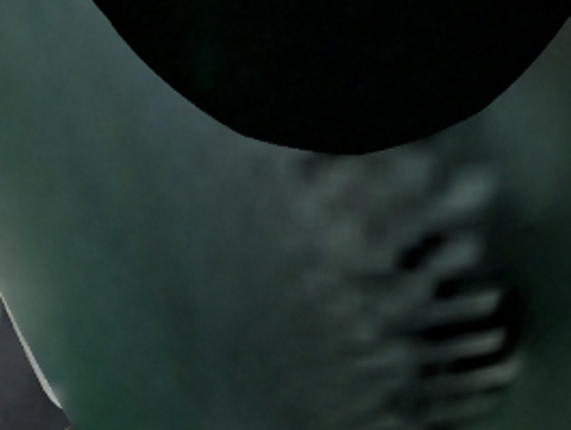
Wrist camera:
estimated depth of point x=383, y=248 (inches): 0.8
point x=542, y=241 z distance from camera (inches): 0.8
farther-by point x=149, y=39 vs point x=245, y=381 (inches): 1.8
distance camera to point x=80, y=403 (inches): 1.4
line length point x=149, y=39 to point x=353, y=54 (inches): 1.1
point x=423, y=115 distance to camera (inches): 3.3
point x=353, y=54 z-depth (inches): 3.2
